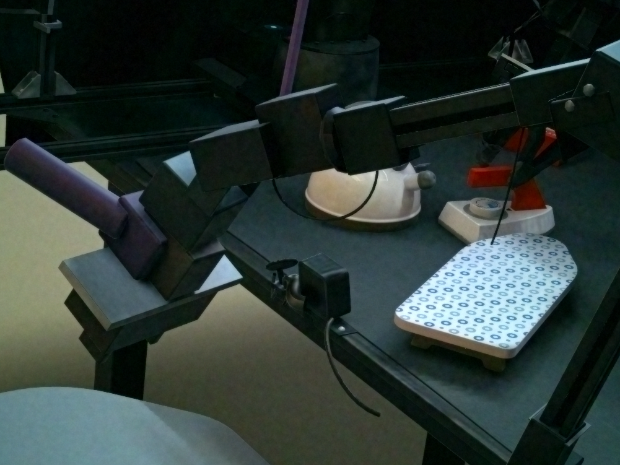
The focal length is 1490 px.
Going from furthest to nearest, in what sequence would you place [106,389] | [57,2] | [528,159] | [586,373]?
[106,389], [57,2], [528,159], [586,373]

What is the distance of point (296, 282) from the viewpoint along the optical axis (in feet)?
4.45

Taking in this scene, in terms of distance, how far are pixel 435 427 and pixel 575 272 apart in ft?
0.90

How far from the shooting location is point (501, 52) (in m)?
2.17

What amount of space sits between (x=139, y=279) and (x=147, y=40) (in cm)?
97.7

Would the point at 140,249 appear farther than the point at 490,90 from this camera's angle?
Yes

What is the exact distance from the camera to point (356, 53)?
178.5cm

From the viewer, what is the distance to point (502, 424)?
1204 mm

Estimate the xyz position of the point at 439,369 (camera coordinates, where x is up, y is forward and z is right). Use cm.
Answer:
(-11.8, 128.0, 11.1)

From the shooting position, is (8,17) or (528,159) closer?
(528,159)

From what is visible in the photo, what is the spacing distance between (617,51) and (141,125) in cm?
113.5

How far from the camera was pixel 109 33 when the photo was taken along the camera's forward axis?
5.975 ft

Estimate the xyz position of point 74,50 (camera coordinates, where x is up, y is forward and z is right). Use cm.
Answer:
(22.0, 180.2, -28.5)

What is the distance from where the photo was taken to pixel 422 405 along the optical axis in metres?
1.23

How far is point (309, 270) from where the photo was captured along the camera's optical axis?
52.36 inches

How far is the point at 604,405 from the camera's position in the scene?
1.25m

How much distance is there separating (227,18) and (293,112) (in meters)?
1.15
